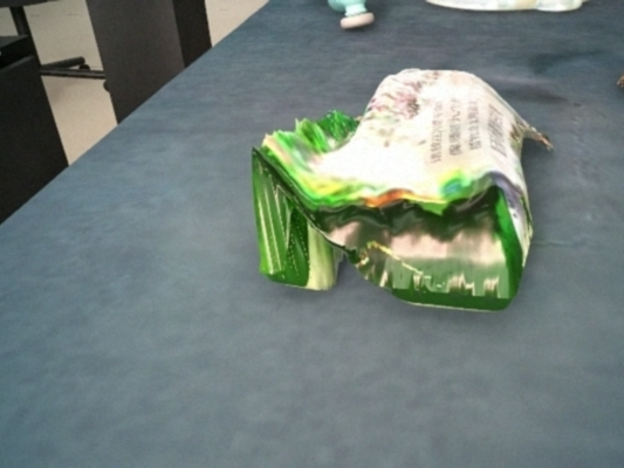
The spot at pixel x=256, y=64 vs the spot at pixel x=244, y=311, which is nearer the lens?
The spot at pixel x=244, y=311 is closer.
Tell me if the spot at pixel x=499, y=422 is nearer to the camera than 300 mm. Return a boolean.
True
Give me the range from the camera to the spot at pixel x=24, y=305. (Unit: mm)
The depth is 236 mm.
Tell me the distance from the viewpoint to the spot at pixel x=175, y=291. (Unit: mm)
Looks like 236 mm.
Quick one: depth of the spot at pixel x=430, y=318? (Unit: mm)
It's 211 mm away.
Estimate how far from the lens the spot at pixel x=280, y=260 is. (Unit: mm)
Roughly 219 mm.
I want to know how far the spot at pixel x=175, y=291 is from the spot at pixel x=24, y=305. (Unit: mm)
The distance is about 59 mm.
